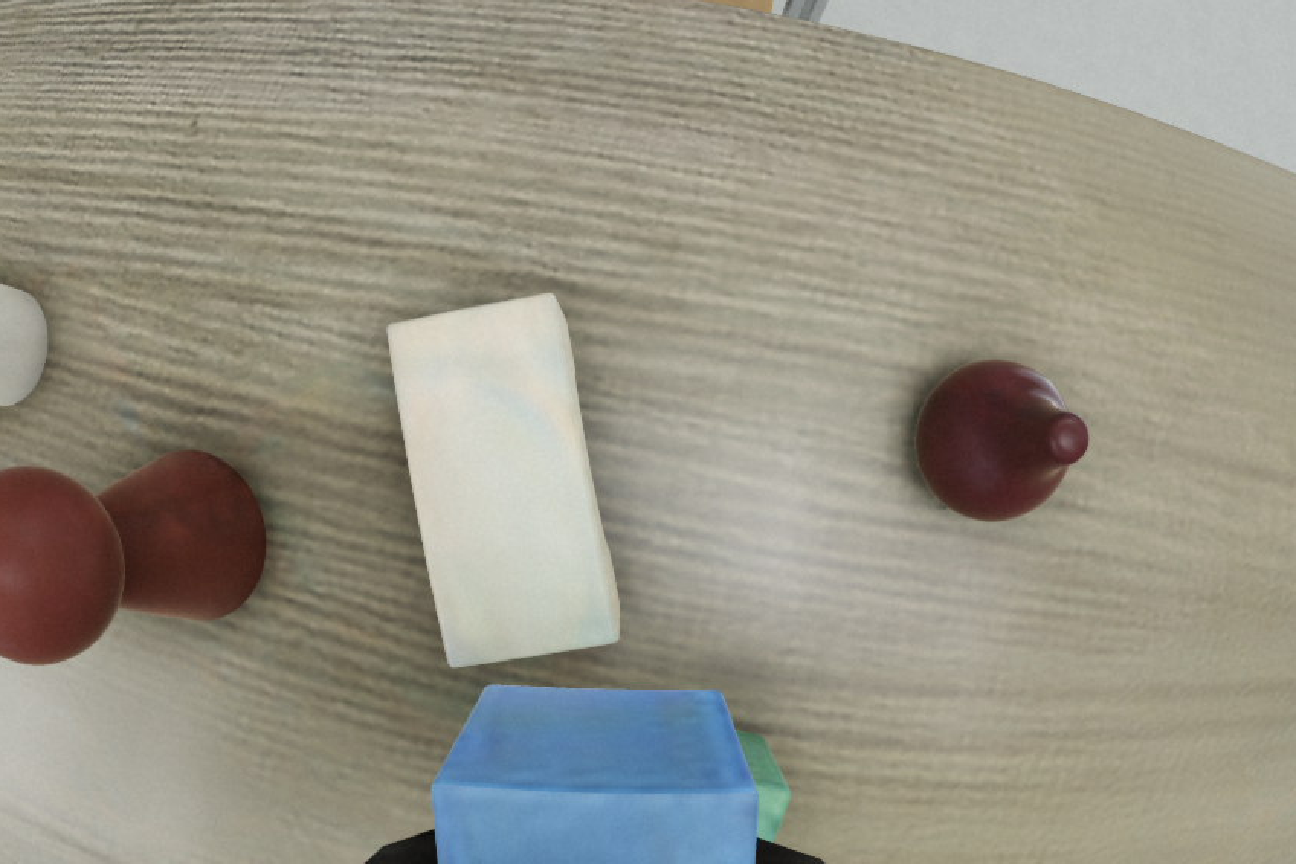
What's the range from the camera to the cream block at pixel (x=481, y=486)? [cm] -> 13.1 centimetres.
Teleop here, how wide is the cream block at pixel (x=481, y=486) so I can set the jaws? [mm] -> 30 millimetres.
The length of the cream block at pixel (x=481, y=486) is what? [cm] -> 6.0 centimetres.
